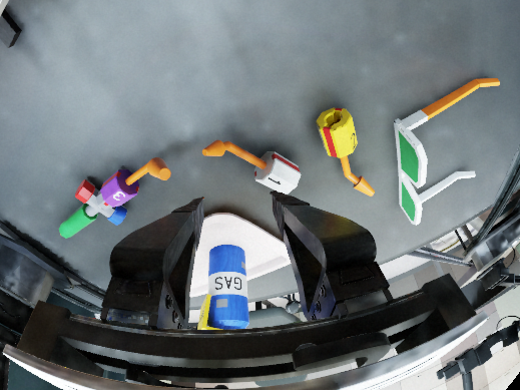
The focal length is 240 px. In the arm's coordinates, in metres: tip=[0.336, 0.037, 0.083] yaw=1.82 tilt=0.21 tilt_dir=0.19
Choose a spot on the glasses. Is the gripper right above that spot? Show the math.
Glasses: pixel (408, 159)
Where the gripper would land: (234, 149)
Error right in the picture ≈ 0.146 m
Error up in the picture ≈ 0.002 m
Picture right, in the arm's axes = (cos(yaw), sin(yaw)) = (cos(1.82), sin(1.82)) = (-0.247, 0.969)
Picture up, in the arm's axes = (-sin(yaw), cos(yaw)) = (-0.969, -0.247)
Move = error right × picture right + error up × picture up = 0.146 × (-0.247, 0.969) + 0.002 × (-0.969, -0.247) = (-0.038, 0.141) m
New position = tip + move = (0.336, 0.037) + (-0.038, 0.141) = (0.298, 0.178) m
Distance to move = √((-0.038)² + 0.141²) = 0.146 m
Lined up (within 0.02 m)? 0.146 ≥ 0.02, so no
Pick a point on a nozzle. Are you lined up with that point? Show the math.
Nozzle: pixel (123, 181)
Where the gripper would land: (234, 149)
Error right in the picture ≈ -0.091 m
Error up in the picture ≈ -0.017 m
Picture right, in the arm's axes = (cos(yaw), sin(yaw)) = (cos(1.82), sin(1.82)) = (-0.247, 0.969)
Picture up, in the arm's axes = (-sin(yaw), cos(yaw)) = (-0.969, -0.247)
Move = error right × picture right + error up × picture up = -0.091 × (-0.247, 0.969) + (-0.017) × (-0.969, -0.247) = (0.039, -0.084) m
New position = tip + move = (0.336, 0.037) + (0.039, -0.084) = (0.375, -0.047) m
Distance to move = √(0.039² + (-0.084)²) = 0.093 m
Lined up (within 0.02 m)? 0.093 ≥ 0.02, so no
